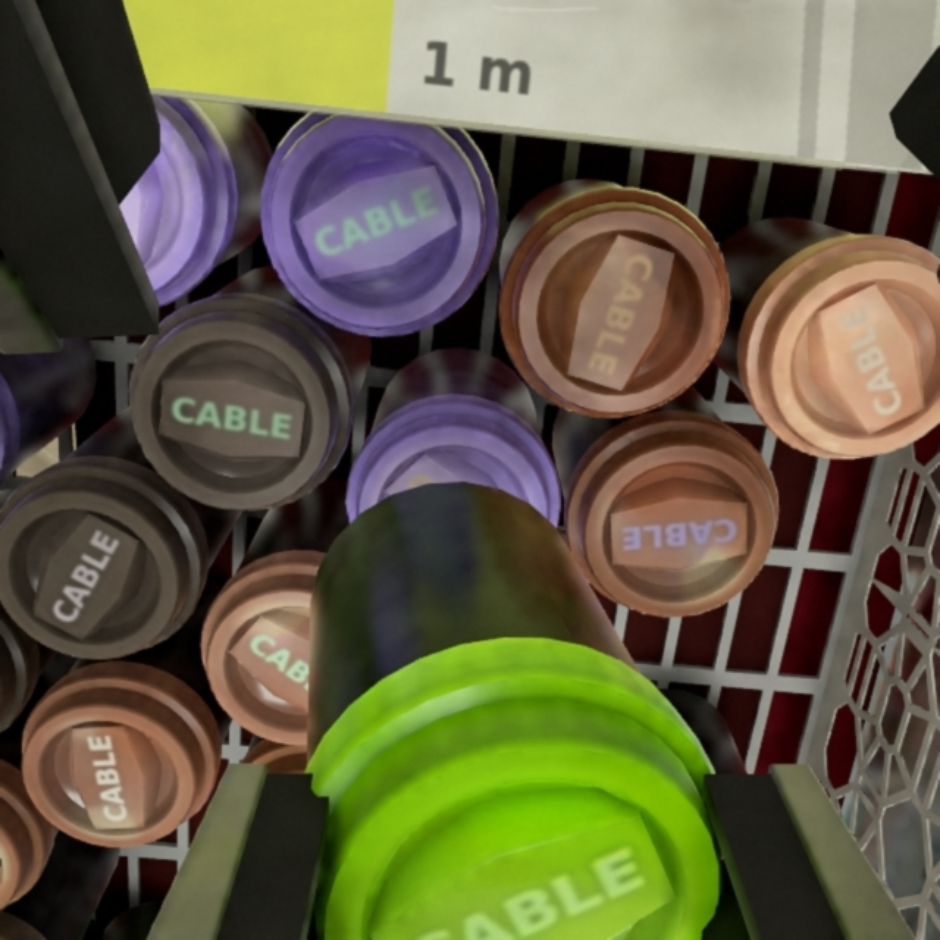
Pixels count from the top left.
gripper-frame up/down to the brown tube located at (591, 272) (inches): up 2
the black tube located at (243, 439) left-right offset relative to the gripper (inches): left 2
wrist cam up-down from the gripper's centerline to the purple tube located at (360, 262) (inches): up 2
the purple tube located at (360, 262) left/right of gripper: left
